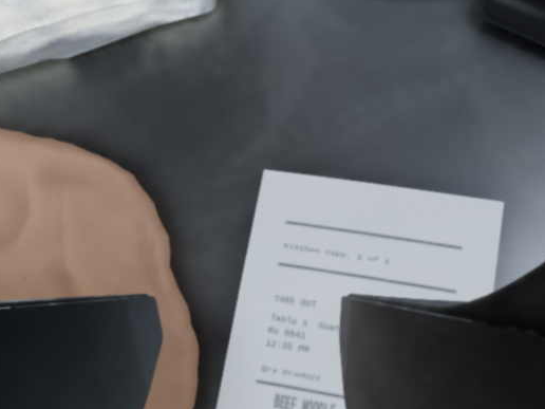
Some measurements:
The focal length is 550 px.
point <87, 252> depth estimate = 18.0 centimetres.
point <220, 318> observed depth = 18.3 centimetres.
real distance point <220, 318> to point <73, 261> = 5.0 centimetres.
